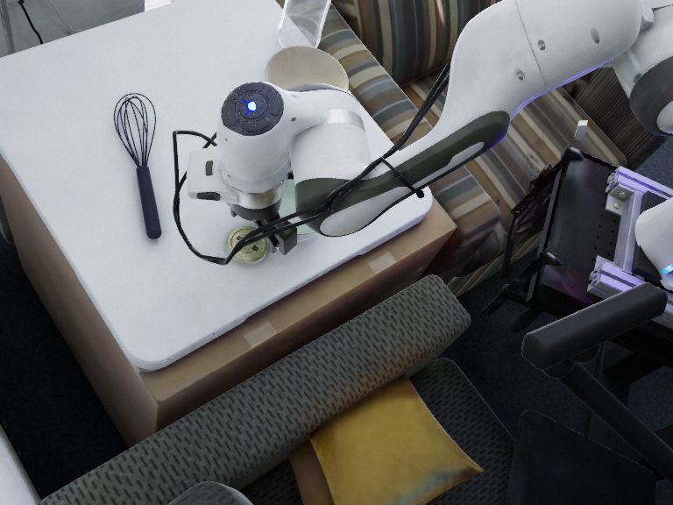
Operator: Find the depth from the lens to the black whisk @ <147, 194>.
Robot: ~113 cm
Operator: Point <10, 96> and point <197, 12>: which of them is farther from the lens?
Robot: Point <197, 12>
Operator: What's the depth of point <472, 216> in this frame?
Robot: ~137 cm
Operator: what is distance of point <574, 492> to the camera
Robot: ~134 cm
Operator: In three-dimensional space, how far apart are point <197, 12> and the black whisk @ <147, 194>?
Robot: ~44 cm
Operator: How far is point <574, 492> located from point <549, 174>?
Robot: ~59 cm
